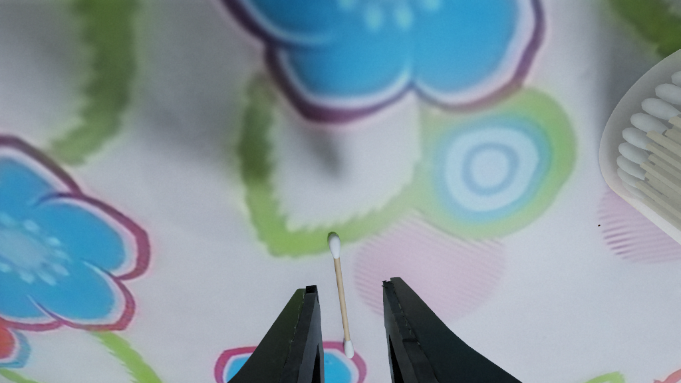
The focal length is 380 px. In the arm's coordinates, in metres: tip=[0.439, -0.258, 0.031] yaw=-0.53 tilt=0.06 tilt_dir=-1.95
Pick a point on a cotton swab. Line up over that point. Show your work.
Cotton swab: pixel (334, 239)
Going straight down, the gripper lands at: (344, 226)
Offset right in the picture: about -0.003 m
Offset up in the picture: about -0.004 m
Picture right, in the arm's axes = (cos(yaw), sin(yaw)) = (cos(-0.53), sin(-0.53)) = (0.863, -0.506)
Picture up, in the arm's axes = (-sin(yaw), cos(yaw)) = (0.506, 0.863)
Move = offset right * picture right + offset up * picture up = -0.003 * (0.863, -0.506) + (-0.004) * (0.506, 0.863) = (-0.005, -0.002) m
Target = tip + move = (0.439, -0.258) + (-0.005, -0.002) = (0.434, -0.260) m
Length of the move = sqrt((-0.005)^2 + (-0.002)^2) = 0.005 m
Already lined up (within 0.02 m)? 0.005 < 0.02, so yes
